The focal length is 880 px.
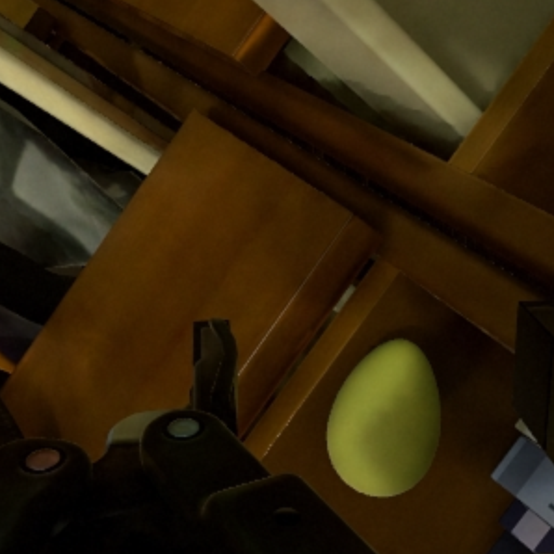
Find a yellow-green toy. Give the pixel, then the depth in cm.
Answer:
(406, 413), 28.3 cm

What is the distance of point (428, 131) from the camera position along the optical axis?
0.37 m

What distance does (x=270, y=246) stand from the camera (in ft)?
1.03

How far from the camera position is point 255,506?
0.311 ft

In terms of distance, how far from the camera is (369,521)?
0.35 m

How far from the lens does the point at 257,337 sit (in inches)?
11.82

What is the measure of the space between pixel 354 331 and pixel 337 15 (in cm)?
10.4

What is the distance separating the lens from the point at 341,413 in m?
0.29

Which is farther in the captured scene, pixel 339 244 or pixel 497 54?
pixel 497 54

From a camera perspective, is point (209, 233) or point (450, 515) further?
point (450, 515)

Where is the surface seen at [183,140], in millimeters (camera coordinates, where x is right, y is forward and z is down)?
(-41, 379, -59)

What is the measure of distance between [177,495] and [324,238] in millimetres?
197

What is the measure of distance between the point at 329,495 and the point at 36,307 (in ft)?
0.53

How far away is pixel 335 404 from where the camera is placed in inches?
11.73

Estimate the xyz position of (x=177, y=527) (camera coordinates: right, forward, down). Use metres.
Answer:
(-0.013, 0.117, 0.033)

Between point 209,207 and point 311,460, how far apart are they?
10.5 centimetres

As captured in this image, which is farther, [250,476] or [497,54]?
[497,54]

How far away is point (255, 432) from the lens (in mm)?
311
